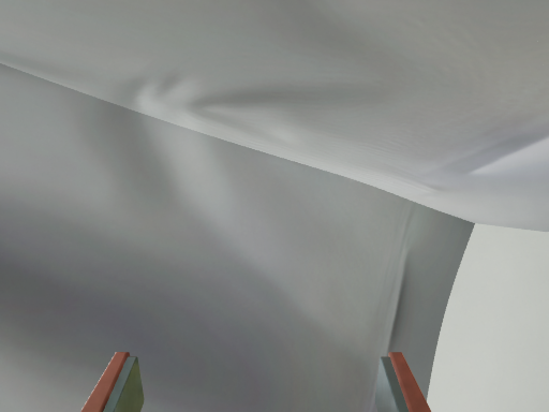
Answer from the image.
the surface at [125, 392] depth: 12.6cm
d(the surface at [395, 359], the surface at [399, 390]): 1.1cm
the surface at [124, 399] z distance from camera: 12.5cm
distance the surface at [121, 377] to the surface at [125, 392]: 0.5cm
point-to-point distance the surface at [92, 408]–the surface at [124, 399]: 1.0cm
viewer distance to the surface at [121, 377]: 12.8cm
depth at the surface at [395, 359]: 13.4cm
